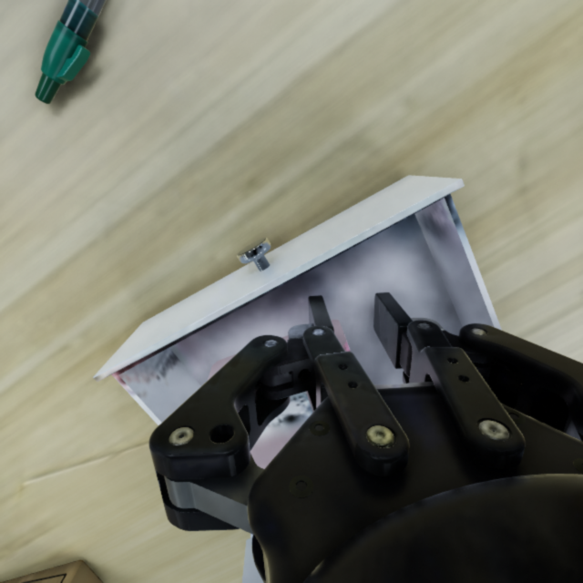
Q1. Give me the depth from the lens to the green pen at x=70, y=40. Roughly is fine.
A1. About 14 cm.

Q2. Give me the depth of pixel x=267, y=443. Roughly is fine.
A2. About 18 cm.

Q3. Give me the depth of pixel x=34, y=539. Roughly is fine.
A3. About 25 cm.

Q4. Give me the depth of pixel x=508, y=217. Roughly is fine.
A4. About 18 cm.

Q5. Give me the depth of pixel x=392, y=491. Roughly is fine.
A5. About 7 cm.

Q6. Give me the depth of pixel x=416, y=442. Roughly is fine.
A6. About 8 cm.

